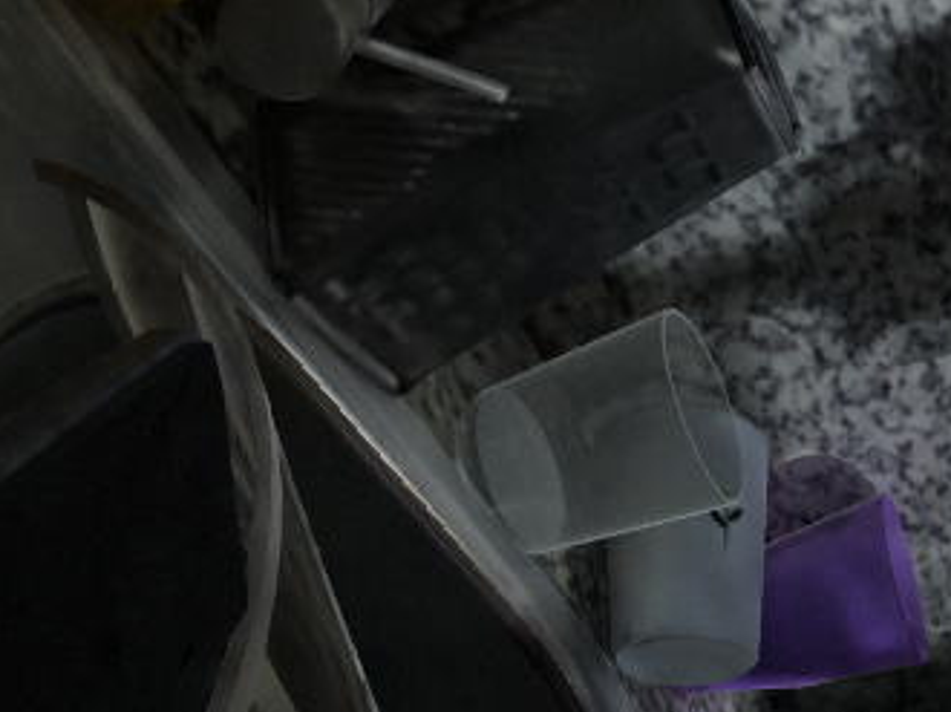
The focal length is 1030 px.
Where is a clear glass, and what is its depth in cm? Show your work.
Position in the image: (537, 436)
Edge pixels: (572, 351), (631, 529)
Size in pixels = √((631 - 572)² + (529 - 351)²) = 188 px
Physical size ≈ 7.4 cm
Distance = focal length · physical size / size in pixels = 1030 · 7.4 / 188 = 40.5 cm
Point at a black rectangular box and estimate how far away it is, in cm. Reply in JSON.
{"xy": [652, 99], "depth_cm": 30.2}
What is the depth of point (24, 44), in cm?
25.7
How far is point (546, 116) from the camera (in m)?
0.311
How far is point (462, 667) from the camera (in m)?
0.437
